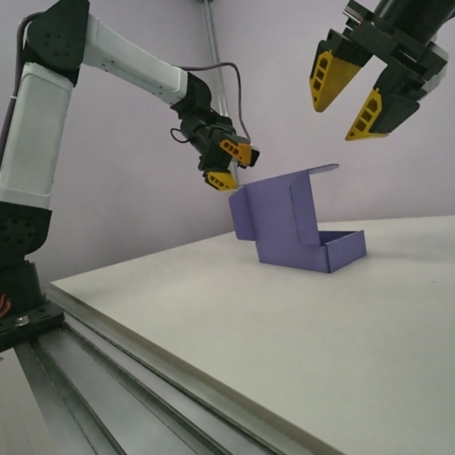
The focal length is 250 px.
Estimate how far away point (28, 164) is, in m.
0.34
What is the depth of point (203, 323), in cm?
25.8
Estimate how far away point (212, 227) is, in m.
1.01
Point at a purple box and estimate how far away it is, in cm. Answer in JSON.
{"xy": [275, 208], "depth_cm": 38.9}
